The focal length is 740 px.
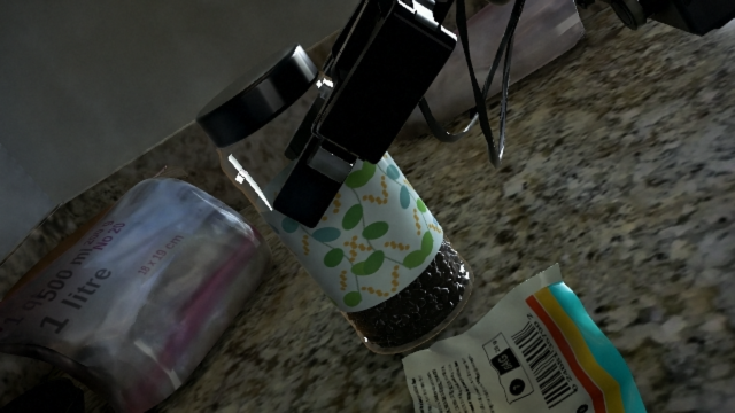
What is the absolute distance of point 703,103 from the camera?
1.318ft

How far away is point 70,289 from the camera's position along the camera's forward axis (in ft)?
1.659

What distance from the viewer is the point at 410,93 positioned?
0.274 m

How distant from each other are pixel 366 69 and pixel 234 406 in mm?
243

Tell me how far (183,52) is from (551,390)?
53.4cm

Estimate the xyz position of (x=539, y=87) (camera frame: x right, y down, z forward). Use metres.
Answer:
(0.129, -0.090, 0.558)

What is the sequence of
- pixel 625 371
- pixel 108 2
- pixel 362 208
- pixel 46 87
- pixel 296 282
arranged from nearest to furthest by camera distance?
pixel 625 371 < pixel 362 208 < pixel 296 282 < pixel 108 2 < pixel 46 87

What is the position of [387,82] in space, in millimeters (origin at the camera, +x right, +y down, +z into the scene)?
(7, -46, 272)

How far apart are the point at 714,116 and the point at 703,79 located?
0.156 ft

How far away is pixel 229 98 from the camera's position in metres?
0.320

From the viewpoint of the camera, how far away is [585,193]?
398mm

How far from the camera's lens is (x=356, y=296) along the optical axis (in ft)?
1.147

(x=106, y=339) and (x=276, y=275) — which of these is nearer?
(x=106, y=339)

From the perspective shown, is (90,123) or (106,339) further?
(90,123)

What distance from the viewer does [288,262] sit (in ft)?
1.853

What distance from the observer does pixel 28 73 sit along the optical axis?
729 mm

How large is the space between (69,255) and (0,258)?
0.702 ft

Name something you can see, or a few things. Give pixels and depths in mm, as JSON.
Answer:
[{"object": "clear bag", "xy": [124, 337], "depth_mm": 486}]
